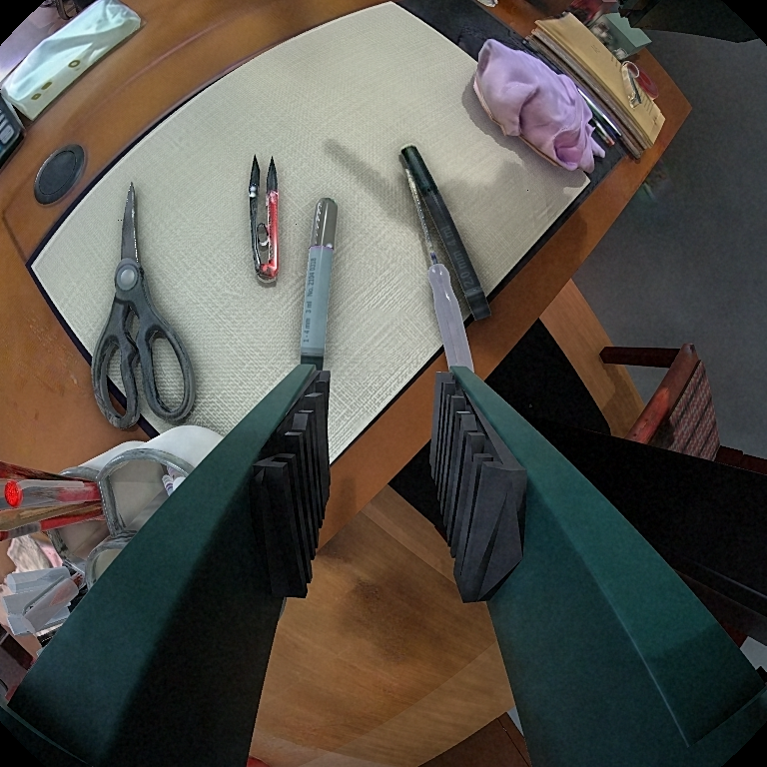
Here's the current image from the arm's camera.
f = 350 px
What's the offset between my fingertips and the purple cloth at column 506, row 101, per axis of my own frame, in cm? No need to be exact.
11 centimeters to the right, 19 centimeters up and 20 centimeters forward, gripper frame.
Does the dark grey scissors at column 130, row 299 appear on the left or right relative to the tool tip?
Left, as far as I can tell.
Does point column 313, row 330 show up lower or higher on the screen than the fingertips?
Point column 313, row 330 is higher in the picture.
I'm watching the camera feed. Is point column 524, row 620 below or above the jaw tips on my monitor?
Point column 524, row 620 appears below the jaw tips in the photo.
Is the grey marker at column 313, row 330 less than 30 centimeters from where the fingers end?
Yes.
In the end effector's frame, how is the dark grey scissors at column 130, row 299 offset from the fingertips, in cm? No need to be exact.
In the end effector's frame, the offset from the fingertips to the dark grey scissors at column 130, row 299 is 17 centimeters to the left, 3 centimeters up and 13 centimeters forward.
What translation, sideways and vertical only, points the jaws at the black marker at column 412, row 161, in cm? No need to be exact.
I'd say 3 centimeters to the right and 12 centimeters up.
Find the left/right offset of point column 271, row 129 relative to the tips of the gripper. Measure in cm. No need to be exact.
8 centimeters to the left, more or less.
